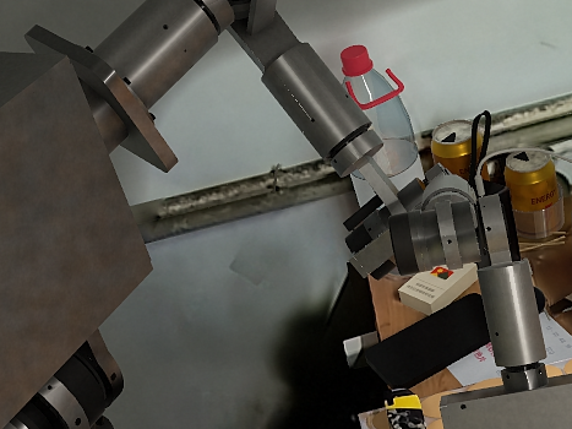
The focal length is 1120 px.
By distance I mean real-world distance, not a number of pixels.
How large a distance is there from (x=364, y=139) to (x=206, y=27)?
20.3 centimetres

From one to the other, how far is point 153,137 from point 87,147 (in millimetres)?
88

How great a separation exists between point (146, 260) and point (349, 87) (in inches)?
13.84

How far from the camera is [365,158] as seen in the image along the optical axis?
3.901 ft

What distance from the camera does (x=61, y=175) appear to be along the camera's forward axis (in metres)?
1.014

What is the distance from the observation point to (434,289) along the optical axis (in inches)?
55.38

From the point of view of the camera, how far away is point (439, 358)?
1318 mm

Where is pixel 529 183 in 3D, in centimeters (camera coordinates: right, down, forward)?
(31.1, -4.0, 142.9)

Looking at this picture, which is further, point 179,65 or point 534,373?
point 179,65

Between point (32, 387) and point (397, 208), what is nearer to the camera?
point (32, 387)

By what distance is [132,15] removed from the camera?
1.142 meters

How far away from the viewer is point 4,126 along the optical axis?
3.125ft

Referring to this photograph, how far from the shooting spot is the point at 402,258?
0.902 metres

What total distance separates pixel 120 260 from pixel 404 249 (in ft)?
1.050

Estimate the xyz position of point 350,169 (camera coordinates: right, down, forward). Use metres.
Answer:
(0.070, -0.048, 1.217)

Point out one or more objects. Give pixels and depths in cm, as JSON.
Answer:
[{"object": "black phone", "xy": [415, 342], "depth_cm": 135.2}]

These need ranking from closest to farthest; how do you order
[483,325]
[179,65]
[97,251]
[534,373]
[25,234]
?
[534,373]
[25,234]
[97,251]
[179,65]
[483,325]

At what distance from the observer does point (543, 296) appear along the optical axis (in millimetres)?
1352
